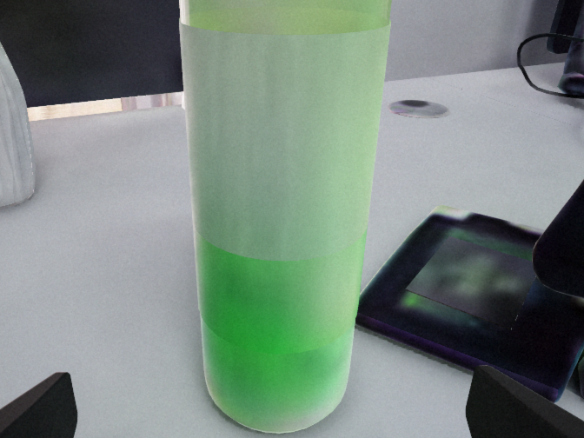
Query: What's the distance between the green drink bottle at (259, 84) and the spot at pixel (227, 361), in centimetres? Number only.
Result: 10.3
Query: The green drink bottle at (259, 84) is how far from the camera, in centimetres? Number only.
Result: 13.1
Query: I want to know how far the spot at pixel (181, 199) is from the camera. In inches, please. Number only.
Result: 14.9
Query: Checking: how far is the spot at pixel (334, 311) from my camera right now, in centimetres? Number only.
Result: 17.4
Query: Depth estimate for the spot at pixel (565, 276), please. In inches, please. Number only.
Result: 8.6
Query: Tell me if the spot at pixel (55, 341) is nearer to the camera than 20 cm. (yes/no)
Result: no
